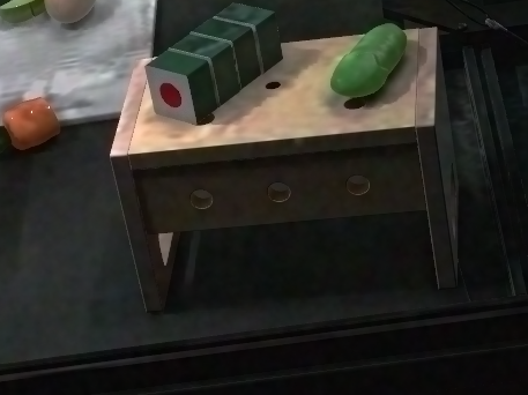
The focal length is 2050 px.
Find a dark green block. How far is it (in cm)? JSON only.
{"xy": [264, 23], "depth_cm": 133.4}
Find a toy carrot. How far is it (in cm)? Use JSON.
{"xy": [34, 125], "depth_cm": 156.6}
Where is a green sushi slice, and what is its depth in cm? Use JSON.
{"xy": [224, 29], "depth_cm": 133.2}
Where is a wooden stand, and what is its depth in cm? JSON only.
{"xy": [307, 139], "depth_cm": 127.0}
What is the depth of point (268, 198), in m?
1.299
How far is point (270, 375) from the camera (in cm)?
128.1
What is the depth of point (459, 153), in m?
1.454
